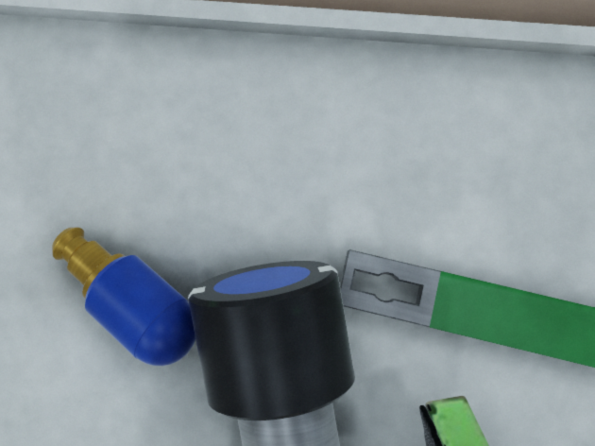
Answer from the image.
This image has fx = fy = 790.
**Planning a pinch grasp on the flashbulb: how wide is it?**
about 1.8 cm

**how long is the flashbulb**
about 4.4 cm

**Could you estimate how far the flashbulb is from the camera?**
about 18.1 cm

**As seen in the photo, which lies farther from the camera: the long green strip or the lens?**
the long green strip

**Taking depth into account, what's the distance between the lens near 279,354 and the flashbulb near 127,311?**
about 3.9 cm

